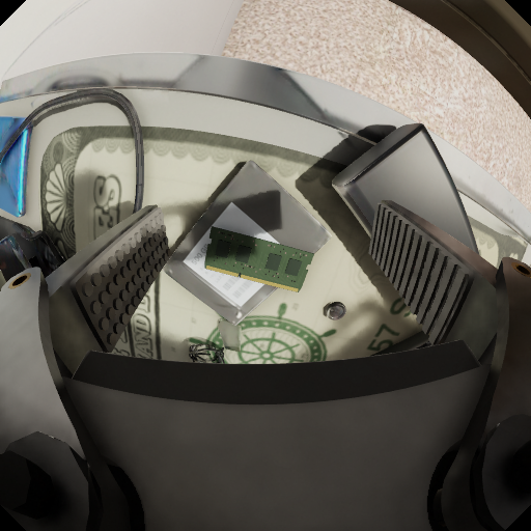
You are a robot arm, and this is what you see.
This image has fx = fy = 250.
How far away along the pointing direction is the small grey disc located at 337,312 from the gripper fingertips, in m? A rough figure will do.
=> Counting only the direction the gripper points, the small grey disc located at 337,312 is ahead of the jaw tips by 0.04 m.
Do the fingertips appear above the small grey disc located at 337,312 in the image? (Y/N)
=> Y.
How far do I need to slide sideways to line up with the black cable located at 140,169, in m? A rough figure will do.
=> Lining my fingers up with the black cable located at 140,169 takes a sideways move of 0.08 m left.
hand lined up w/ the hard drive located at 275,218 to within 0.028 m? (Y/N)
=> Y
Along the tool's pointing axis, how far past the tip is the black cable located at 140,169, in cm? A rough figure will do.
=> Along the tool axis, the black cable located at 140,169 sits beyond the tool tip by 5 cm.
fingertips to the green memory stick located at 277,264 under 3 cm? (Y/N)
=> N
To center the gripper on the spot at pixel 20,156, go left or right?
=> The spot at pixel 20,156 lies to the gripper's left.
